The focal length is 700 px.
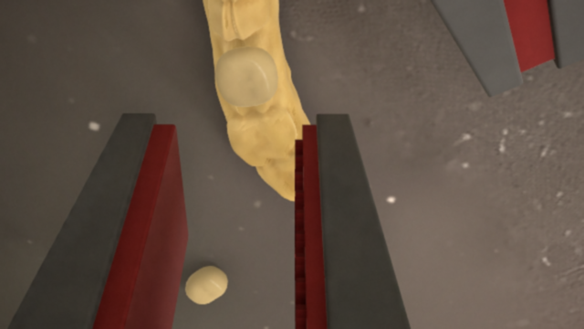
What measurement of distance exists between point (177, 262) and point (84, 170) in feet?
0.165

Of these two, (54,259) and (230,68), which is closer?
(54,259)

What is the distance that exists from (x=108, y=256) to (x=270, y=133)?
0.049 m

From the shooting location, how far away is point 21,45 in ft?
0.409

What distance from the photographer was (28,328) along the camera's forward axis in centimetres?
6.6

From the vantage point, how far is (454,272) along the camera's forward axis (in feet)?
0.517

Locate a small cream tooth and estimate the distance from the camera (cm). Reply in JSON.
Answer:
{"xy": [205, 289], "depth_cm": 15.2}

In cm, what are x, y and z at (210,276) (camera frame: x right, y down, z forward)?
(-1.8, 2.4, 15.2)

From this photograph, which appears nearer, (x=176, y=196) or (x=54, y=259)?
(x=54, y=259)

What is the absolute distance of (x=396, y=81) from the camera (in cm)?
12.9

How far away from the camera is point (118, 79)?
5.07 inches

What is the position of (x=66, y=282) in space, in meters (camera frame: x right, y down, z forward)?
(-0.023, 0.012, 0.071)

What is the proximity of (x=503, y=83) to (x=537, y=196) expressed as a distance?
62 mm

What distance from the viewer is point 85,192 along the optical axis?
8.3cm

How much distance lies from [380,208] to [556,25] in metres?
0.072

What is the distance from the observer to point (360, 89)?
130mm

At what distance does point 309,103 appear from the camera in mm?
132

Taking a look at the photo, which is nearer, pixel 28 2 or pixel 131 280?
pixel 131 280
